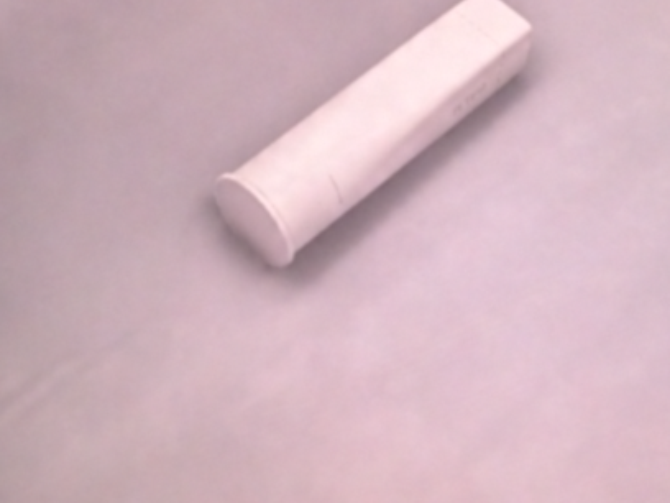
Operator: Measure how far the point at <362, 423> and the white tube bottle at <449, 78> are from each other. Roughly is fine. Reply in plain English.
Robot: Straight-line distance, the point at <362, 423> to the white tube bottle at <449, 78>: 3in.
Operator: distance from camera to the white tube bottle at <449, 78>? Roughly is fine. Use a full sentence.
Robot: From the viewpoint of this photo, the white tube bottle at <449, 78> is 15in away.
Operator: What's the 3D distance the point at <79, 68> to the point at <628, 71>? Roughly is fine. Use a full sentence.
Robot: The actual distance between the point at <79, 68> and the point at <628, 71> is close to 6in.
